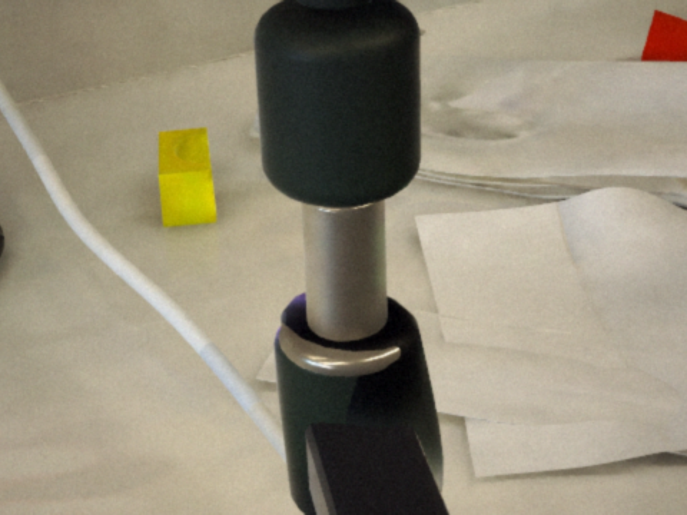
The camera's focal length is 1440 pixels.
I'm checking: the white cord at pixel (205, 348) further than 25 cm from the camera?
yes
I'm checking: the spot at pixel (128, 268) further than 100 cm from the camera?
no
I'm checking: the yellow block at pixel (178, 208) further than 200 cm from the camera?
no
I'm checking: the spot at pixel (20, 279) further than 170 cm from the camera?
no
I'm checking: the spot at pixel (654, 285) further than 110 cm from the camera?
no
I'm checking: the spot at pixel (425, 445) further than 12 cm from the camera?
yes
